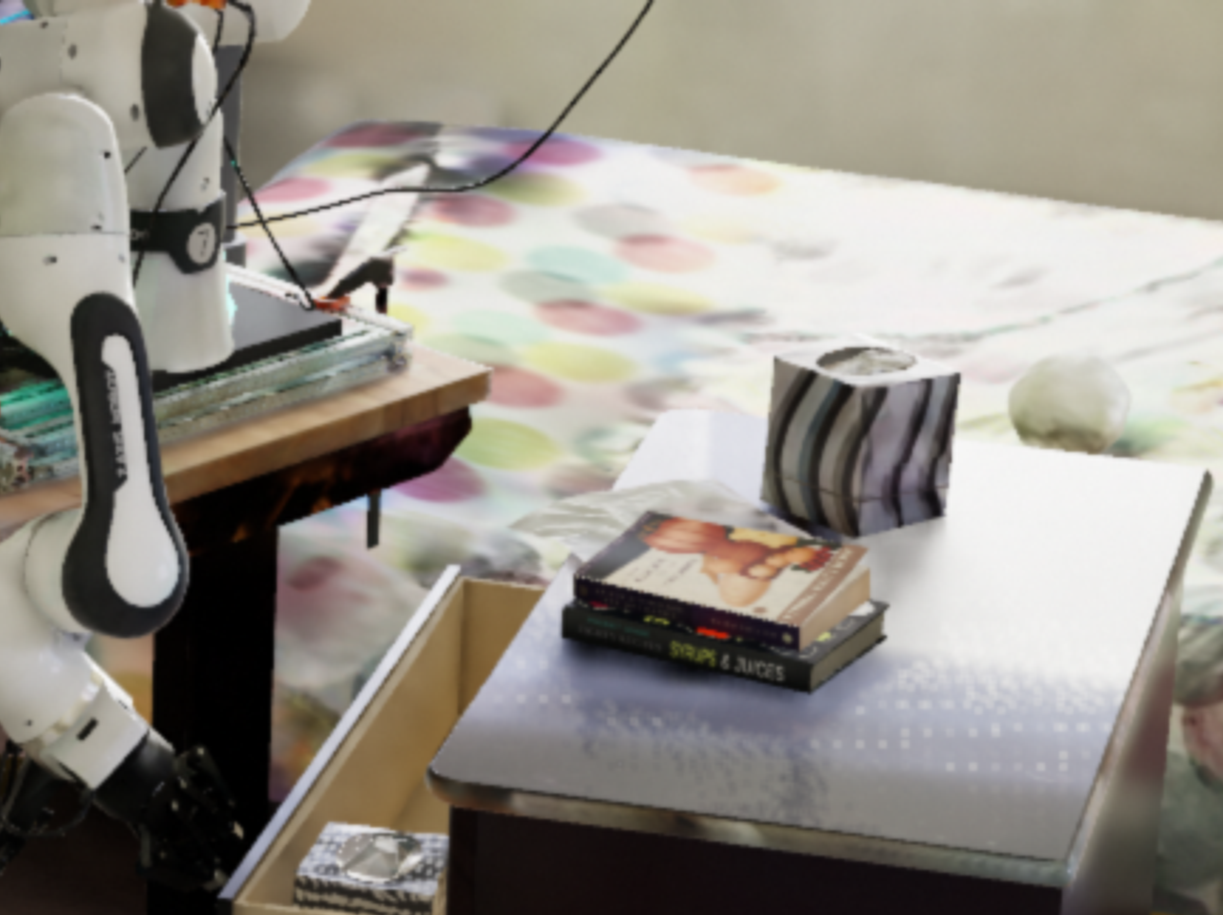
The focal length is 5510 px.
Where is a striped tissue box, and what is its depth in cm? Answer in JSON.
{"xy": [828, 456], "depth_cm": 462.2}
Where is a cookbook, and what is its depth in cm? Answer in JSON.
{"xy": [730, 563], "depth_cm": 439.2}
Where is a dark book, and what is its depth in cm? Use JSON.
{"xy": [580, 622], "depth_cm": 437.5}
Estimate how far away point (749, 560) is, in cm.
439.5
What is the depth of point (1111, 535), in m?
4.660
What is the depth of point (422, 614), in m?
4.849
